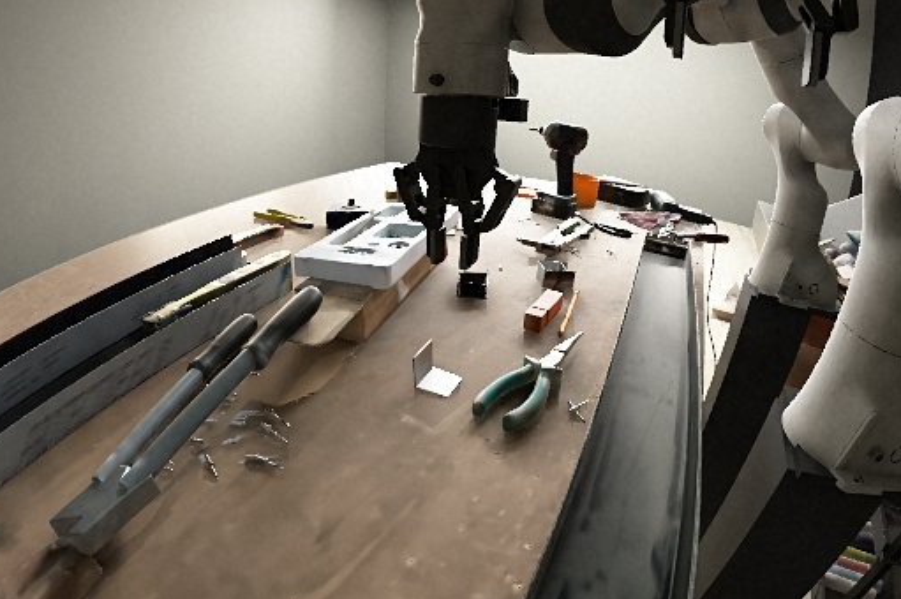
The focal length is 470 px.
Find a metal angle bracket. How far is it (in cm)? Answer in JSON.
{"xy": [434, 384], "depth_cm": 49.7}
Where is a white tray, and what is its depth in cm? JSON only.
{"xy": [383, 277], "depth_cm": 56.4}
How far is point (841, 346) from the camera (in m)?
0.374
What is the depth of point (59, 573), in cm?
19.9
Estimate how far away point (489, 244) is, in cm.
94.4
